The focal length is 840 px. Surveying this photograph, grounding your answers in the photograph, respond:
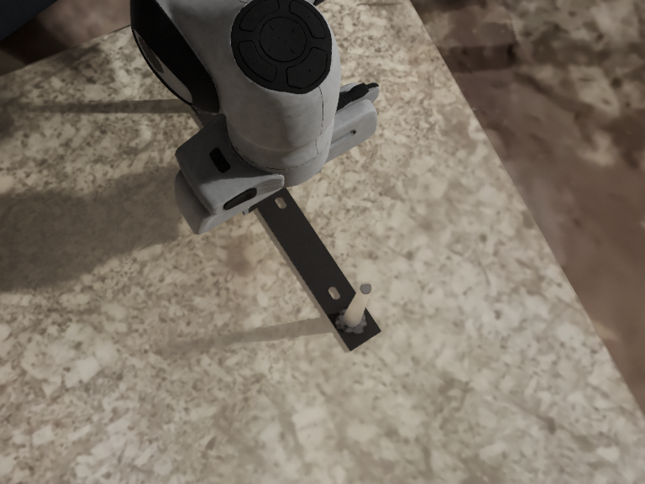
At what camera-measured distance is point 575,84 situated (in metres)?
1.03

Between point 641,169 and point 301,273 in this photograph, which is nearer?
point 301,273

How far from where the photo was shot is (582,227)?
0.99 m

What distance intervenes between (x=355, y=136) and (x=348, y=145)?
0.62 inches

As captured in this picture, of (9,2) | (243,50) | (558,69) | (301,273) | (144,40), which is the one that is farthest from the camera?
(558,69)

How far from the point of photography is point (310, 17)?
0.57 meters

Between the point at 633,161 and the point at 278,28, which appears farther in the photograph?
the point at 633,161

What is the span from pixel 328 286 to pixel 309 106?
33.1 centimetres

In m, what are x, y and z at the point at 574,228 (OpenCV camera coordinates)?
(0.295, -0.015, 0.985)

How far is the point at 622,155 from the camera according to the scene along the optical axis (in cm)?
101.3

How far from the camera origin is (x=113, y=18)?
1027 millimetres

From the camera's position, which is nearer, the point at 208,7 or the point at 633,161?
the point at 208,7

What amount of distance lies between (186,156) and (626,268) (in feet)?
1.81

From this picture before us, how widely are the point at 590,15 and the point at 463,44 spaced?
168 mm

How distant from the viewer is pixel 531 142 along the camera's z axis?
3.328ft

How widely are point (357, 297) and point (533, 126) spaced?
1.296 ft

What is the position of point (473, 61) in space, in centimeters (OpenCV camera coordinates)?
(18.7, -22.4, 104.5)

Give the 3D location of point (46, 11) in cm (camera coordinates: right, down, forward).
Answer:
(-33.7, -28.1, 102.8)

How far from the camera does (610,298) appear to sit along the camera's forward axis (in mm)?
965

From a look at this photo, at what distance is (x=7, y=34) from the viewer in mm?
1010

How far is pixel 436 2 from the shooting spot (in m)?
1.06

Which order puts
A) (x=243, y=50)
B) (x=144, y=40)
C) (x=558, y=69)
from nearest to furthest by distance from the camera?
(x=243, y=50) → (x=144, y=40) → (x=558, y=69)

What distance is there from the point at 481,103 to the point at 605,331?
1.009 feet
